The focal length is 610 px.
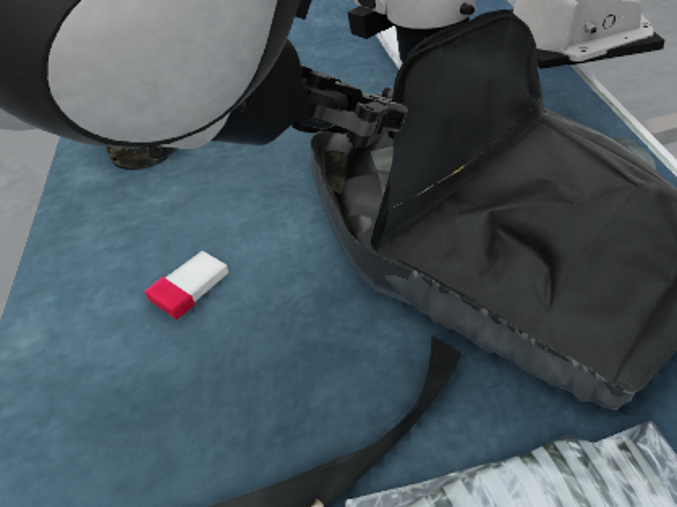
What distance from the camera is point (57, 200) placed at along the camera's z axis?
29.30 inches

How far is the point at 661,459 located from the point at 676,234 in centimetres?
19.3

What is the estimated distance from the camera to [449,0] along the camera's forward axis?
512mm

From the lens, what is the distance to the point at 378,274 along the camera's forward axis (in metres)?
0.581

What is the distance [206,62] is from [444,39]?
13.26 inches

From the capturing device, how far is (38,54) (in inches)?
6.66

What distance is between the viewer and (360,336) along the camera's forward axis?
1.878 ft

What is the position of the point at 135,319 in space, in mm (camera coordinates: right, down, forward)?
(-182, 50, 616)

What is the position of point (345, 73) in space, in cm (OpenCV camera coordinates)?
(1.2, -26.9, 86.8)

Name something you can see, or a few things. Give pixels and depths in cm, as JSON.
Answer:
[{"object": "dark backpack", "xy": [554, 259], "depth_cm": 51.1}]

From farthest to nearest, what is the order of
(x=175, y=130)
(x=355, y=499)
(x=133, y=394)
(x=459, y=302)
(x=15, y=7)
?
(x=133, y=394)
(x=459, y=302)
(x=355, y=499)
(x=175, y=130)
(x=15, y=7)

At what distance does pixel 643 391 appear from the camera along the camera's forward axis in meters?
0.503

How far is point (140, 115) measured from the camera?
0.193 meters

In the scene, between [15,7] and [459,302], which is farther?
[459,302]

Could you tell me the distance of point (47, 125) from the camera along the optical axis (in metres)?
0.197

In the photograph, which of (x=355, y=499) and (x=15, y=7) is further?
(x=355, y=499)

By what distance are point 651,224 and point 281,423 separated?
0.362 m

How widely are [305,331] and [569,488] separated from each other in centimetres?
24.8
